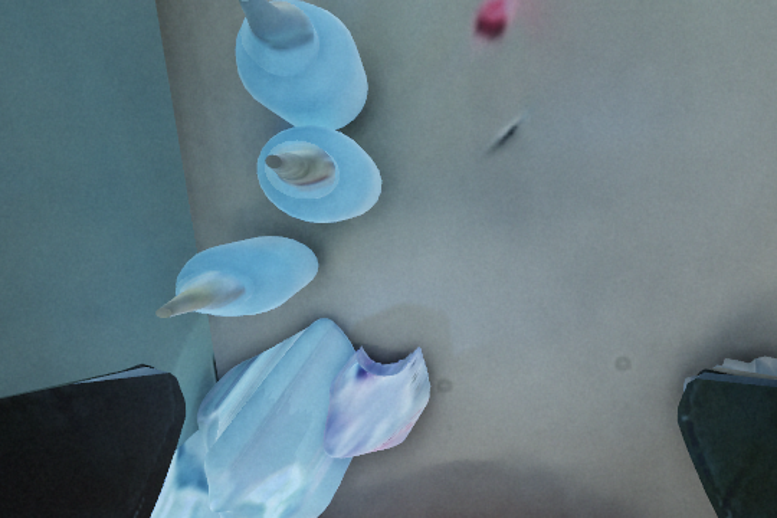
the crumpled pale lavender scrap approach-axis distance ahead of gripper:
3.4 inches
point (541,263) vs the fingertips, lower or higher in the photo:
higher
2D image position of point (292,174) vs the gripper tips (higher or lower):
higher
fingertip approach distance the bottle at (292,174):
2.6 inches
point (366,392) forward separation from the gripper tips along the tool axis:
3.6 inches
